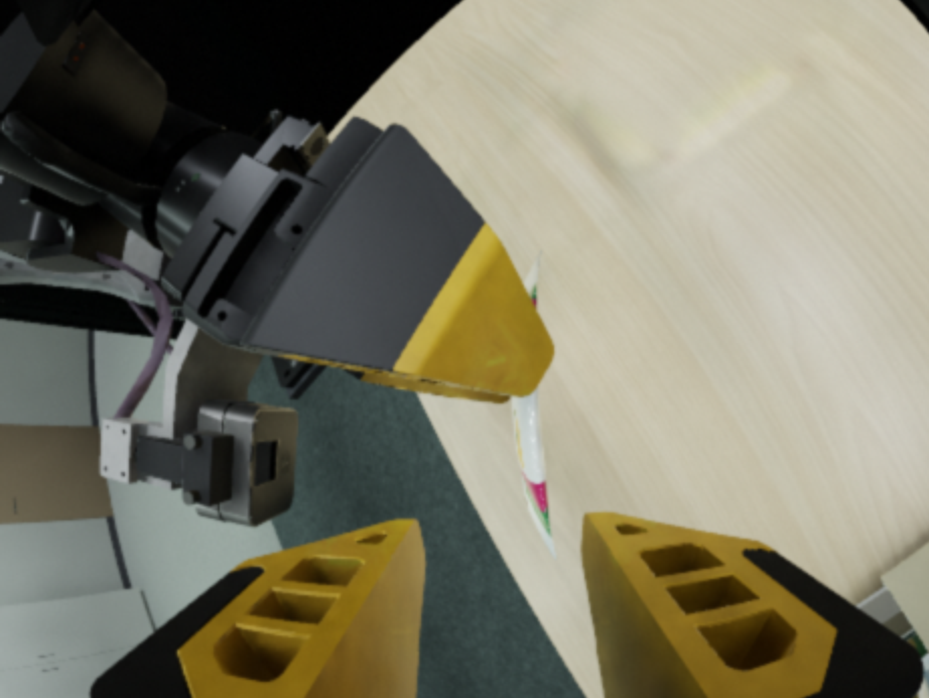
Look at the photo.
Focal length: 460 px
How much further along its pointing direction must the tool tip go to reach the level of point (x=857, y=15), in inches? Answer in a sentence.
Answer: Measured along the approach axis, the fingertips are short of point (x=857, y=15) by 8.6 in.
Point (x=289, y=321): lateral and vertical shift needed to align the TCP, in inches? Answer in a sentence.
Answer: The end effector points straight at point (x=289, y=321) after shifting 1.7 in to the left and 1.7 in up.
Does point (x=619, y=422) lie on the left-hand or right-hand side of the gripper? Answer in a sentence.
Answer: Relative to the end effector, point (x=619, y=422) falls on the right.
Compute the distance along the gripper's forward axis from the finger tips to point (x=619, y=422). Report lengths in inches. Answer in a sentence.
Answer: Projected onto the approach axis, the distance from the fingertips to point (x=619, y=422) comes to 6.9 in.
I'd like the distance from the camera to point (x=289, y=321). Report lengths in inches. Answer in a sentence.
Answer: In camera coordinates, point (x=289, y=321) has a depth of 3.4 in.
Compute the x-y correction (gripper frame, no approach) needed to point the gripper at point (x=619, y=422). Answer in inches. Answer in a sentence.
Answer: The alignment correction needed for point (x=619, y=422) in the tool frame is 3.0 in to the right and 3.1 in down.
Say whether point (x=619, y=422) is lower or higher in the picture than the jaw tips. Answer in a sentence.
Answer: Point (x=619, y=422) is higher in the picture.
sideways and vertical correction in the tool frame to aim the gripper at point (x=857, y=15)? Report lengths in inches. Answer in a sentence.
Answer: In the gripper's frame, pointing the fingers straight at point (x=857, y=15) calls for a shift of 10.9 in to the right and 9.2 in up.
